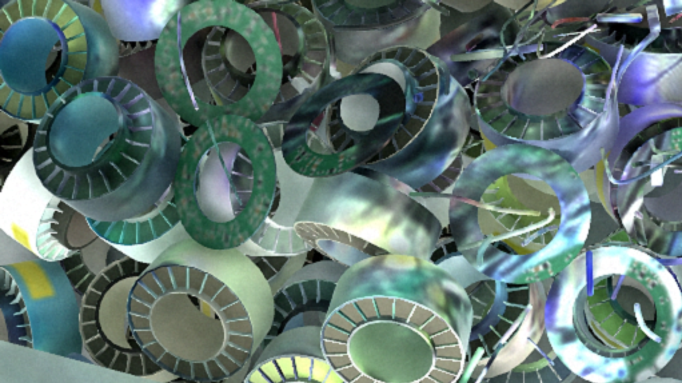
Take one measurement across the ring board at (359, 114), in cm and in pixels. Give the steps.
True size ≈ 6.5 cm
Edges: (285, 159), (402, 89)
Apparent size = √((402 − 285)² + (159 − 89)²) = 136 px
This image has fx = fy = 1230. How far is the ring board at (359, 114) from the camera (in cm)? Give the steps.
Depth = focal length × true size ÷ apparent size = 1230 × 6.5 ÷ 136 = 58.8 cm
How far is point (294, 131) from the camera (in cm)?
59.7
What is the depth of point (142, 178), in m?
0.59
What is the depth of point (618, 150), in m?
0.58
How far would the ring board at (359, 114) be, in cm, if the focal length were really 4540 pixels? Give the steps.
Depth = focal length × true size ÷ apparent size = 4540 × 6.5 ÷ 136 = 217.0 cm
